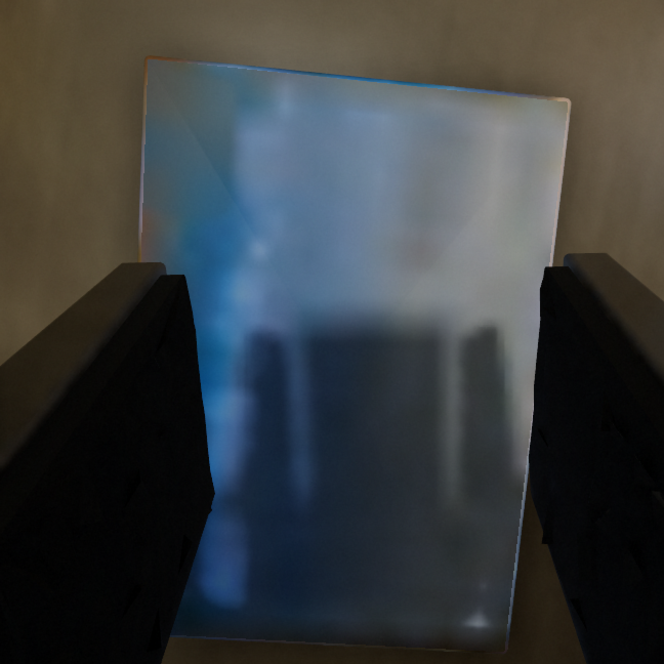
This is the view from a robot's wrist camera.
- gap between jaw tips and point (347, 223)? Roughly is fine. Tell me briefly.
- 7 cm away.
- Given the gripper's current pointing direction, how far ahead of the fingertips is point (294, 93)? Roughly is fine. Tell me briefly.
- About 8 cm.
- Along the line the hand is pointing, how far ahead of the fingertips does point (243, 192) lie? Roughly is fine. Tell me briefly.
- Point (243, 192): 7 cm.
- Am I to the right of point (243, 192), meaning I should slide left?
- Yes
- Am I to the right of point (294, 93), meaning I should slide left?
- Yes
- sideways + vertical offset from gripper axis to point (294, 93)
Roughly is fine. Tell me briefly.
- You'd move 1 cm left and 2 cm up.
